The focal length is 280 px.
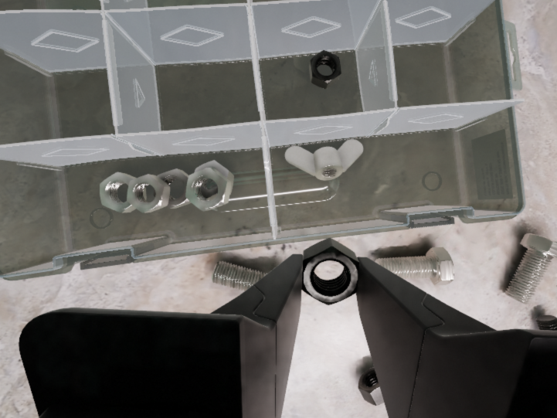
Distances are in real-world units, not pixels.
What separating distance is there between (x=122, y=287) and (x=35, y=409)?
0.329 ft

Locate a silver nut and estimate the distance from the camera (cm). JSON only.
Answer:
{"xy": [109, 201], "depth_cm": 19.0}

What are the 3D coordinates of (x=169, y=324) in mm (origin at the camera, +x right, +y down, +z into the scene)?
(-13, 14, 36)

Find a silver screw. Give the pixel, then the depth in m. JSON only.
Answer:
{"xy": [541, 249], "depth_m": 0.178}

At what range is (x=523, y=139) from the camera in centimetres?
19.7

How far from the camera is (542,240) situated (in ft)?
0.58

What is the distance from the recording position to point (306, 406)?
205mm

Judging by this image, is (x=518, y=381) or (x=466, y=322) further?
(x=466, y=322)

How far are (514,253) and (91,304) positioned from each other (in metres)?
0.32

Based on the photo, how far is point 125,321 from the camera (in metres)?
0.04

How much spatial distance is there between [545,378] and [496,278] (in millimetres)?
218

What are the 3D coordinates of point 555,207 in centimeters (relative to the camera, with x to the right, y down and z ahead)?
(21.9, -0.2, 19.7)

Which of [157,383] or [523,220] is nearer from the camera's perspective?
[157,383]

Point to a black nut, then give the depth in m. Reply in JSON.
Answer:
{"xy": [328, 250], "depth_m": 0.097}

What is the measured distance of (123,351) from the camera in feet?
0.12

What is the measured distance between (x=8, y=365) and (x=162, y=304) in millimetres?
109

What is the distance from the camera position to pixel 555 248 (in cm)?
17.4

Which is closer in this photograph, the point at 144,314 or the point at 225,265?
the point at 144,314

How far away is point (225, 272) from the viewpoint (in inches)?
7.42

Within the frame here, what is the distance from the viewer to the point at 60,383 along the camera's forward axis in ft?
0.13
